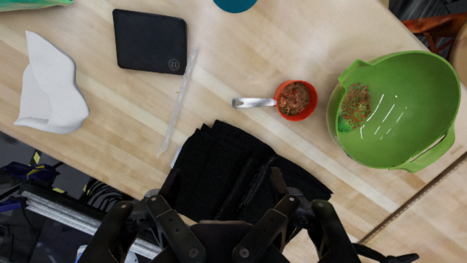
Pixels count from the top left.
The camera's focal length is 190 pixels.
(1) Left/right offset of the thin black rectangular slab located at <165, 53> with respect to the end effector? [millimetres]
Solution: Around 111 mm left.
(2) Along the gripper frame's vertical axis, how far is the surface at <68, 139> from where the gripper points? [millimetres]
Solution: In the gripper's own frame, the vertical correction needed to align with the surface at <68, 139> is 55 mm down.
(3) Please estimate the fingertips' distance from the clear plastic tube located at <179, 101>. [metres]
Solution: About 0.208 m from the clear plastic tube located at <179, 101>.
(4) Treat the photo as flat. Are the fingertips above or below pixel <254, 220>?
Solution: The fingertips appear above pixel <254, 220> in the photo.
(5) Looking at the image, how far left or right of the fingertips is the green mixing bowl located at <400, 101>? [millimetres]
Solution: 323 mm right.
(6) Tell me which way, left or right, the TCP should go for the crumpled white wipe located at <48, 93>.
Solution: I'd say left.
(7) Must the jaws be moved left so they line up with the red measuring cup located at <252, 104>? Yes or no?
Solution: no
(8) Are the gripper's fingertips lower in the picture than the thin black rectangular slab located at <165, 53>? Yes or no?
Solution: Yes.
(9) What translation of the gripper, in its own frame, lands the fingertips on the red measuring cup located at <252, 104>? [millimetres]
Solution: The TCP reaches the red measuring cup located at <252, 104> after a tool-frame translation of 41 mm right, 27 mm up and 169 mm forward.
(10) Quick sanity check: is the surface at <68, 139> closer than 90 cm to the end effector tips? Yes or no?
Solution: yes
